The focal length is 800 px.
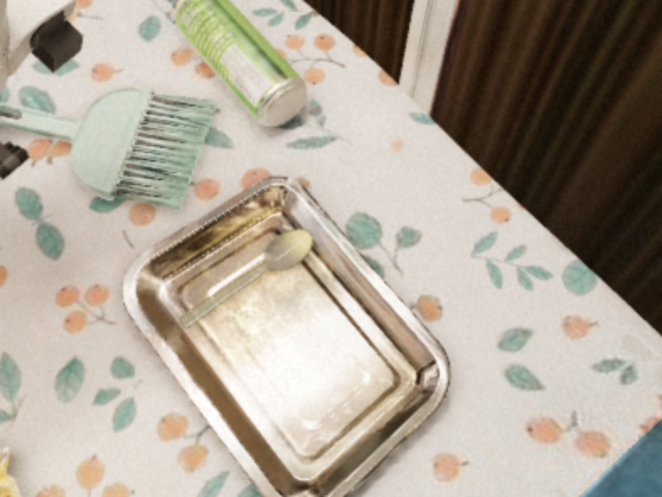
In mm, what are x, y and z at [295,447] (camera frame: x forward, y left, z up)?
(637, 26, -152)

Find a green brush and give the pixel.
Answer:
(118, 120)

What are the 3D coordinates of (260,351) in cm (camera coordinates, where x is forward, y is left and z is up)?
(66.8, 5.6, -8.3)

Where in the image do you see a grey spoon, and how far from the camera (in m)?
[277,251], 0.703 m

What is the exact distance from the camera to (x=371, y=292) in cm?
67.6

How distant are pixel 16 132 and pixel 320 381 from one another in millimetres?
363

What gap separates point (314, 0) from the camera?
104.0cm

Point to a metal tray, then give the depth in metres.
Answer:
[293,373], 0.661 metres

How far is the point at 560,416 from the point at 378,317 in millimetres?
169

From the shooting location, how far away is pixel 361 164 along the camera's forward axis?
0.746 m

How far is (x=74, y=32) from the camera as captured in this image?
0.532 metres

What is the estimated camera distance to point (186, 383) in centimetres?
63.7

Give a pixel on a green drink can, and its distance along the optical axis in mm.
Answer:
(277, 80), 714 mm

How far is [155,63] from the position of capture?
788 mm

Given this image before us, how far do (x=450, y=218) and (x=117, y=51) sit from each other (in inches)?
14.38

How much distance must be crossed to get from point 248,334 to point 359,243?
0.411 feet

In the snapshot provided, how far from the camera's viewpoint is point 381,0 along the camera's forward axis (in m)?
0.868

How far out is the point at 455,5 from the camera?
0.753m
